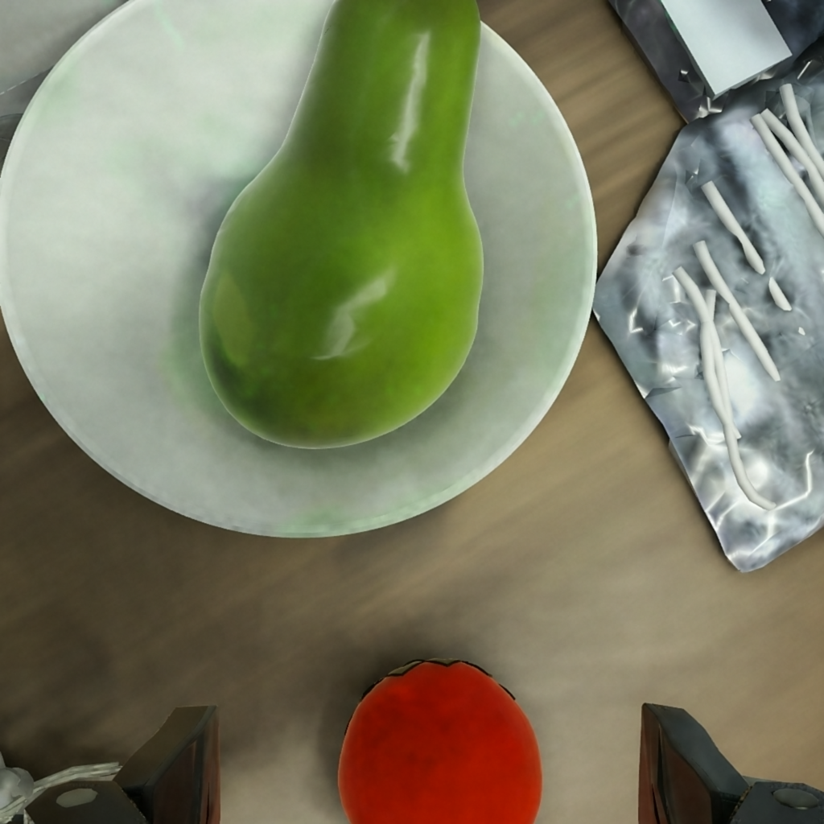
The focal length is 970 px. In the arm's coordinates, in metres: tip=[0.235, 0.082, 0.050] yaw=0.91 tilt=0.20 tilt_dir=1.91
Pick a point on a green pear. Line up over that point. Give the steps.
Green pear: at (339, 214)
Where the gripper would land: (404, 712)
Gap right in the image ≈ -0.017 m
Gap up in the image ≈ 0.097 m
Image right, in the arm's axes = (cos(yaw), sin(yaw)) = (cos(0.91), sin(0.91)) = (0.614, 0.790)
Image up, in the arm's axes = (-sin(yaw), cos(yaw)) = (-0.790, 0.614)
Move = gap right * image right + gap up * image up = -0.017 * (0.614, 0.790) + 0.097 * (-0.790, 0.614) = (-0.087, 0.046) m
Goal = tip + move = (0.235, 0.082) + (-0.087, 0.046) = (0.148, 0.128) m
Length of the move = sqrt((-0.087)^2 + 0.046^2) = 0.098 m
Lined up before the move (within 0.02 m)? 0.098 >= 0.02, so no
